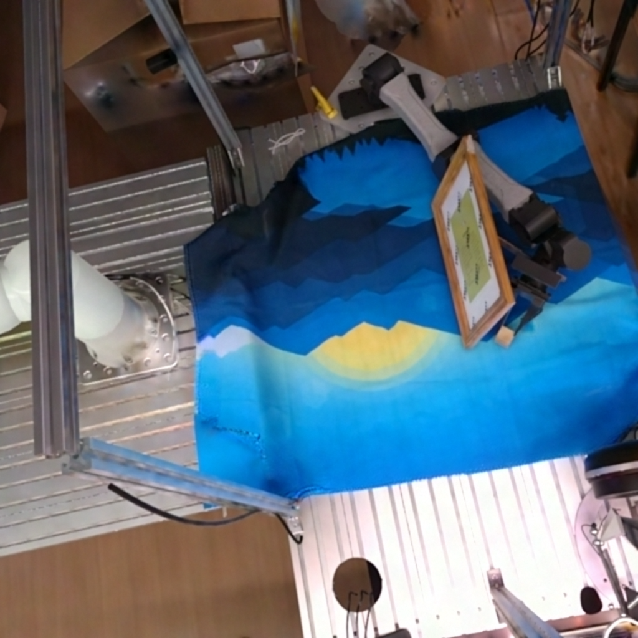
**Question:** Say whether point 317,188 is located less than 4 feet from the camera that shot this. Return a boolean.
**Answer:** False

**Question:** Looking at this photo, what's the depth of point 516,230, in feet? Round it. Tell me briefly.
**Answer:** Its depth is about 5 feet.

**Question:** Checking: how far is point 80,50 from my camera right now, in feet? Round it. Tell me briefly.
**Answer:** 7 feet from the camera.

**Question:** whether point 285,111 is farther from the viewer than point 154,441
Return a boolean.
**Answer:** True

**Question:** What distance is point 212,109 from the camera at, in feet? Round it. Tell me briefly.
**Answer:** Around 5 feet.

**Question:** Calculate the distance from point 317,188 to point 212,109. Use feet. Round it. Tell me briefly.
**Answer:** That's roughly 1 foot.

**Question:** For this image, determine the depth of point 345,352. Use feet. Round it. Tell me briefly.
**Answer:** Roughly 5 feet from the viewpoint.

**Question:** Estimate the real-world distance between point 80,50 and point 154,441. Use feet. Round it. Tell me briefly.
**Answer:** About 4 feet.

